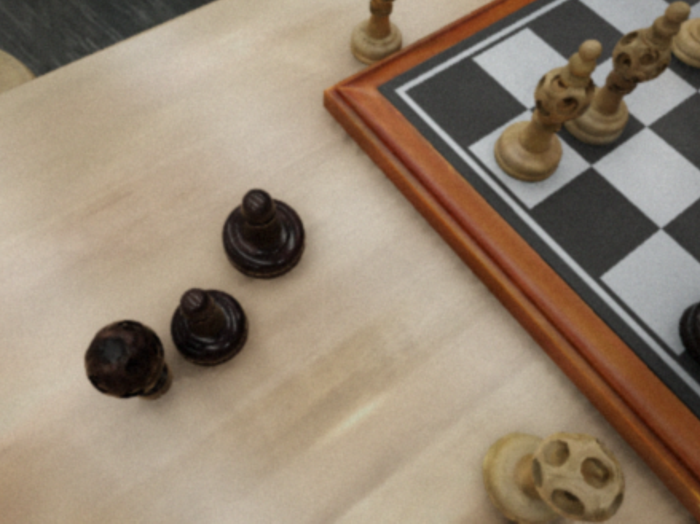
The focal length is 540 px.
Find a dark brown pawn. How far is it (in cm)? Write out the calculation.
Pixel: (259, 236)
Edge pixels: (231, 213), (296, 264)
Span in pixels = √((296 − 231)² + (264 − 213)²) = 83 px
Real span ≈ 3.6 cm
Depth = focal length × real span / span in pixels = 540 × 3.6 / 83 = 23.4 cm
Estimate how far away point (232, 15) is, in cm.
30.6
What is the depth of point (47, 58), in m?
1.58
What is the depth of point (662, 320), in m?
0.21
